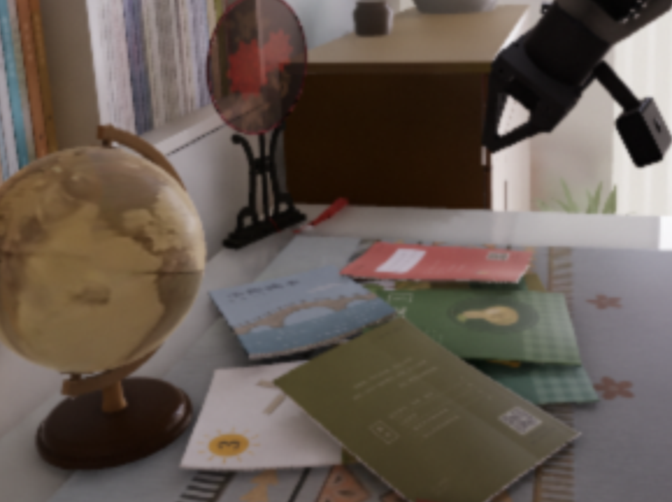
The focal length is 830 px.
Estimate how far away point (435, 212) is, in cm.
135.9
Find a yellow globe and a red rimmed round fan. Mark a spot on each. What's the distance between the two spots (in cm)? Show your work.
Yellow globe: at (56, 233), depth: about 64.9 cm
Red rimmed round fan: at (256, 66), depth: about 122.5 cm
Offset in the image plane: about 18.2 cm
Depth offset = 122.5 - 64.9 = 57.6 cm
Straight-line distance = sqrt(offset in the image plane^2 + depth offset^2) = sqrt(18.2^2 + 57.6^2) = 60.4 cm
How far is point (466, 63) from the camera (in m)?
1.382
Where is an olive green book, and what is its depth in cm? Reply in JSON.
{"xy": [361, 386], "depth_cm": 76.2}
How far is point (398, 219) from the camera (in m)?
1.331
